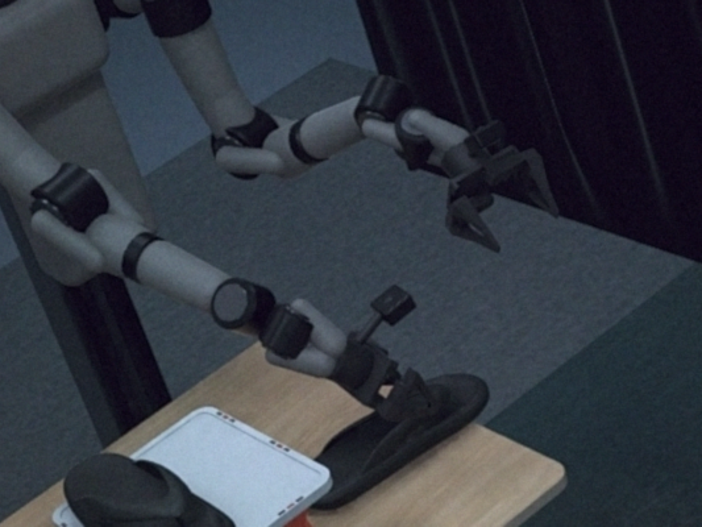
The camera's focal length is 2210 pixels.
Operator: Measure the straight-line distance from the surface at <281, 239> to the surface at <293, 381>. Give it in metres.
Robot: 1.62 m
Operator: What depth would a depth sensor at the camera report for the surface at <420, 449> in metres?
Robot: 2.72 m
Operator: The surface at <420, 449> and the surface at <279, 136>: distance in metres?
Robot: 0.51 m
